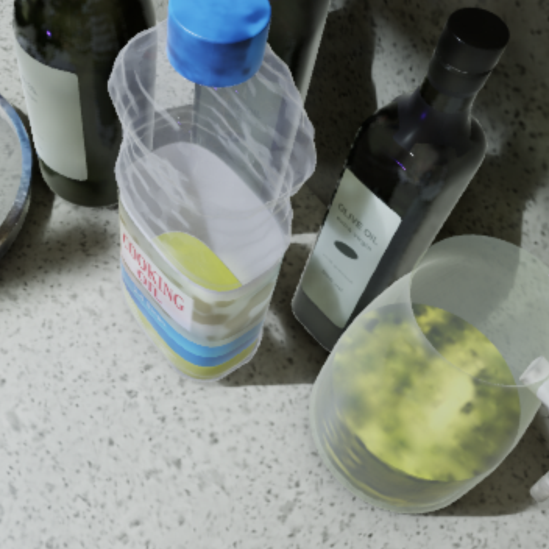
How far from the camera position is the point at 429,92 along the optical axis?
0.347m

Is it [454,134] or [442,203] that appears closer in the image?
[454,134]

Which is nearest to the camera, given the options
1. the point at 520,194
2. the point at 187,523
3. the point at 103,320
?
the point at 520,194

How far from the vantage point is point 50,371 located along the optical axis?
0.499m

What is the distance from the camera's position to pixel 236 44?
0.287 m

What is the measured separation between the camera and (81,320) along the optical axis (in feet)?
1.708

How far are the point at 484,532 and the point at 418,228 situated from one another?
0.212m

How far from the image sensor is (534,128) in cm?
40.1

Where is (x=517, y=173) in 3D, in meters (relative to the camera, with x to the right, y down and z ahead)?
(0.132, -0.056, 0.426)

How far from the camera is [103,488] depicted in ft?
1.539

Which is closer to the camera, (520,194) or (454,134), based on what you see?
(454,134)

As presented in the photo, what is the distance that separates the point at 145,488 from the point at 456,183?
26.3 cm

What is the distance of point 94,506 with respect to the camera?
0.463m

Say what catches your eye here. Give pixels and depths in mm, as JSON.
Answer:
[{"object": "slim bottle", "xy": [379, 231], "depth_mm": 408}, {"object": "plastic cooking oil bottle", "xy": [247, 150], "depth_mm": 312}, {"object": "glass jug", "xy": [493, 334], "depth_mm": 363}]

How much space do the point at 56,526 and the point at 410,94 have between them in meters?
0.321

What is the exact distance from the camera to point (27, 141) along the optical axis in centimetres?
55.5

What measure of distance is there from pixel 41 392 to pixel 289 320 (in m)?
0.179

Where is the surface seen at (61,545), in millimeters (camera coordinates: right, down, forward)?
(-126, 159, 449)
